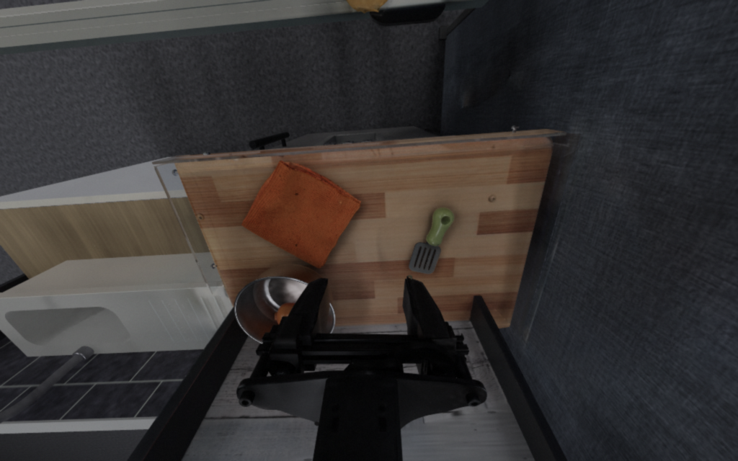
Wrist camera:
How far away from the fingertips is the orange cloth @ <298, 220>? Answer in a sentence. The orange cloth @ <298, 220> is located 6 in from the end effector's fingertips.
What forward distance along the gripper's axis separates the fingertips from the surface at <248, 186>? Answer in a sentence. The surface at <248, 186> lies ahead of the gripper tips, along the gripper axis, by 5 in.
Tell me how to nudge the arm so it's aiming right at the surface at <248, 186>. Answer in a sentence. To face the surface at <248, 186> head-on, the hand should translate 5 in to the left and 1 in up.
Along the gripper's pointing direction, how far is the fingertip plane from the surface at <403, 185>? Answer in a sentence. The forward offset of the surface at <403, 185> from the gripper's fingertips along the tool axis is 5 in.
